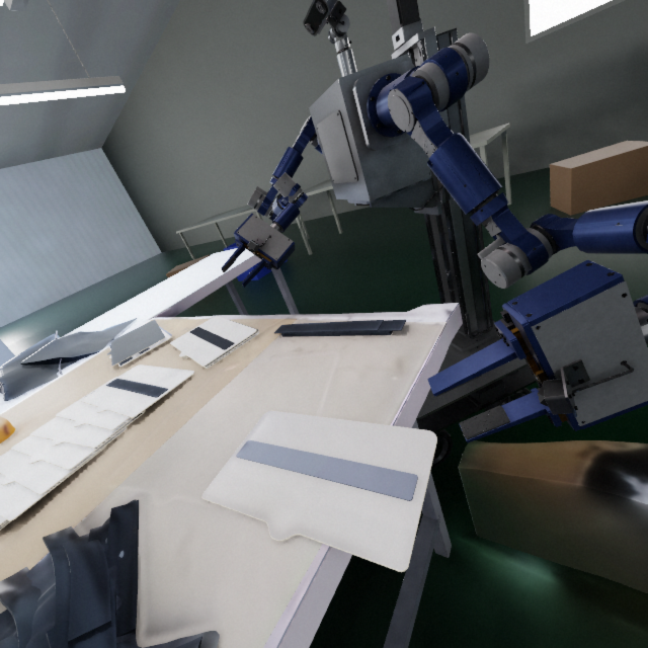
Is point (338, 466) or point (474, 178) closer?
point (338, 466)

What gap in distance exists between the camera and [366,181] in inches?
31.72

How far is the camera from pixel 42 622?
1.082ft

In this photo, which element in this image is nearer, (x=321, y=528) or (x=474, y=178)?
(x=321, y=528)

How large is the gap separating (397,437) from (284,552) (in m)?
0.18

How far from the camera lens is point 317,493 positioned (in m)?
0.38

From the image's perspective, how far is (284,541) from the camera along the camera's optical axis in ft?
1.15

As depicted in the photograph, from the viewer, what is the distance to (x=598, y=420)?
337mm

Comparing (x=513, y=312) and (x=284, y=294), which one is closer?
(x=513, y=312)

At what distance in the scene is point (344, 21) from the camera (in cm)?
76.5

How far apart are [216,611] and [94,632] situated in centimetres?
11.3

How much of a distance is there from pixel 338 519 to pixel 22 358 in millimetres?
1487

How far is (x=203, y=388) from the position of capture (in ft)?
2.28

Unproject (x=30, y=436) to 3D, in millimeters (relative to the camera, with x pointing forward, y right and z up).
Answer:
(733, -654, -252)

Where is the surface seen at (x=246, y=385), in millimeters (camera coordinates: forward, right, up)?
(648, -153, -121)

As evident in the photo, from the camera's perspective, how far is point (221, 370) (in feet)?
2.42

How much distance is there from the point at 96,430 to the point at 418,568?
31.33 inches

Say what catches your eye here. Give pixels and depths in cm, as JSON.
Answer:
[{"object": "black strip", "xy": [316, 327], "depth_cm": 73.3}, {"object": "thin panel", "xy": [360, 510], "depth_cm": 34.9}, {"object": "white panel", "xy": [113, 419], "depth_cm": 67.5}]
